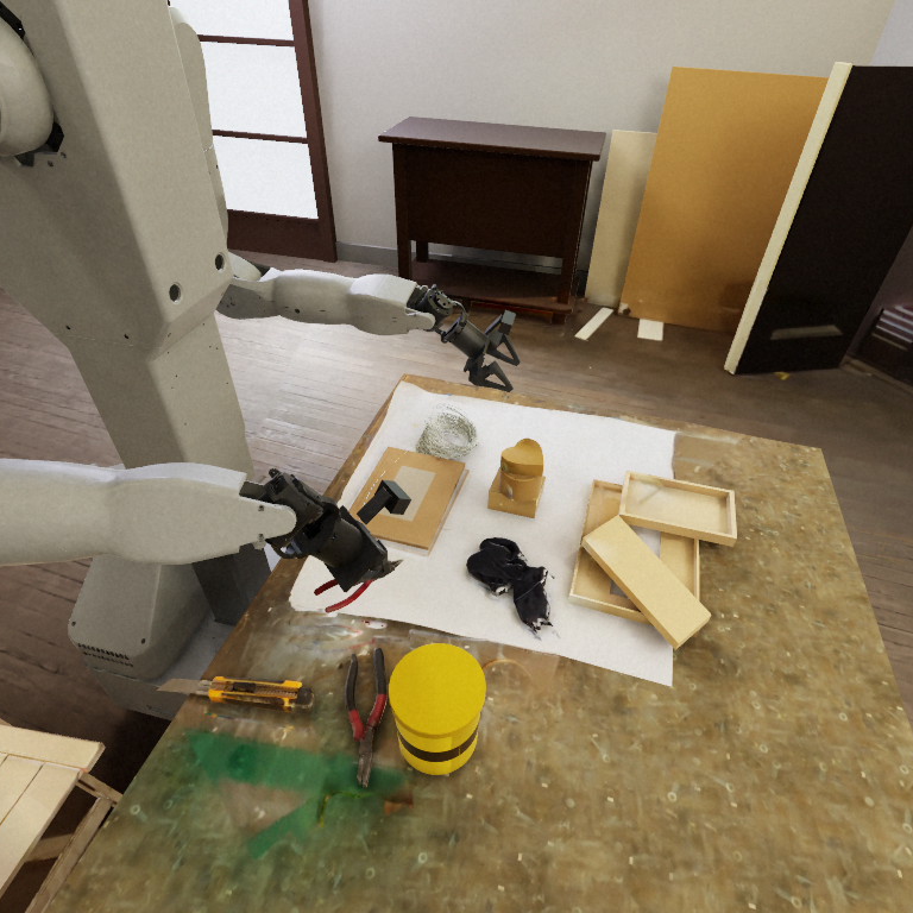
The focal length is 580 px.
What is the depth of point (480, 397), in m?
1.38
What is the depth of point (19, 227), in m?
0.81
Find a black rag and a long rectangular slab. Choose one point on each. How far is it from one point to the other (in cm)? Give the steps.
Black rag: pixel (531, 609), depth: about 91.0 cm
Long rectangular slab: pixel (644, 577), depth: about 93.7 cm
Gap across the image: about 19.1 cm
Depth gap = 93.7 - 91.0 = 2.7 cm
Distance = sqrt(gap across the image^2 + depth gap^2) = sqrt(19.1^2 + 2.7^2) = 19.3 cm
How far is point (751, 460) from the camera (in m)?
1.23
